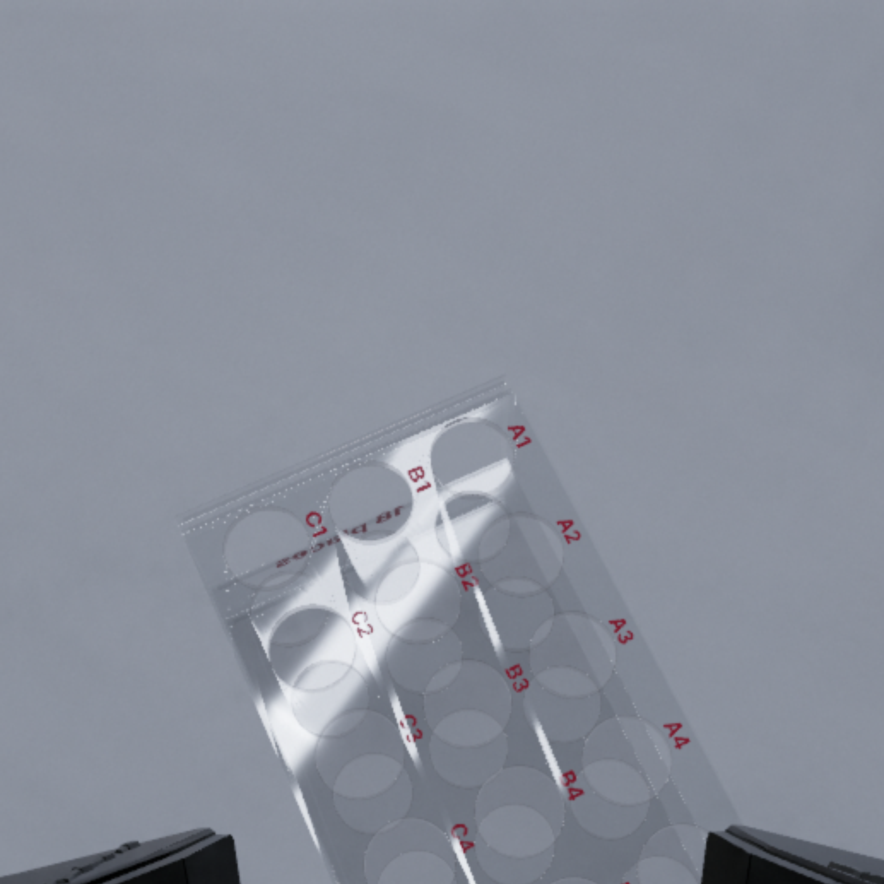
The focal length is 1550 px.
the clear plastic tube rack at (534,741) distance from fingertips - 19.6 cm
